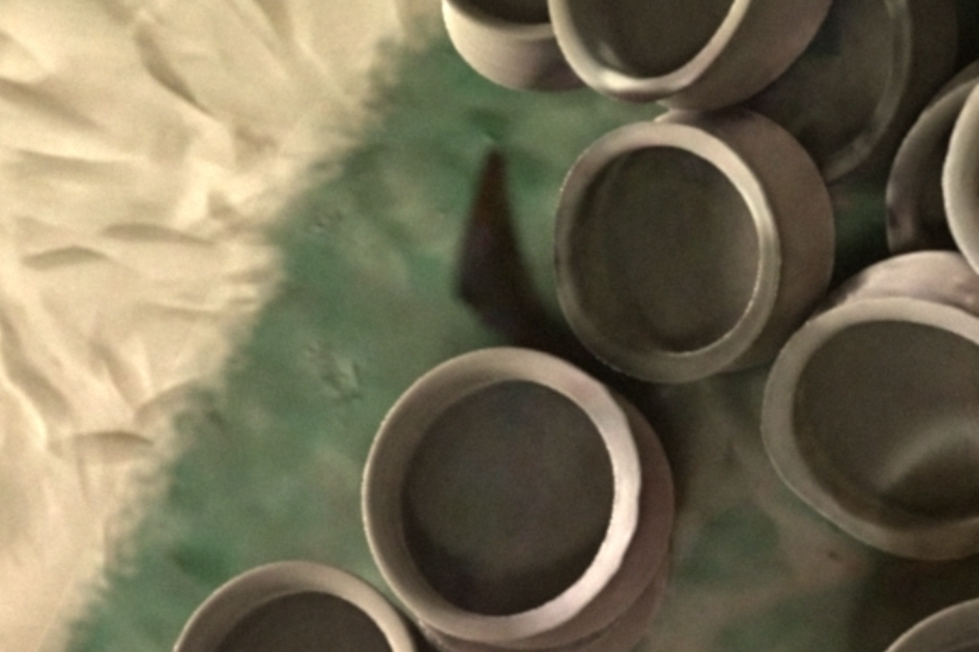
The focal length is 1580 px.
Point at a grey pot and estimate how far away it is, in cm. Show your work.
Pixel: (646, 283)
Endpoints: (555, 277), (832, 208)
Apparent span = √((832 − 555)² + (277 − 208)²) = 285 px
Actual span ≈ 18.7 cm
Distance from the camera = focal length × actual span ÷ apparent span = 1580 × 18.7 ÷ 285 = 103.7 cm
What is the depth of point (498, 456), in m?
1.049
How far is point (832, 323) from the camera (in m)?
0.954
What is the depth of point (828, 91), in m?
1.139
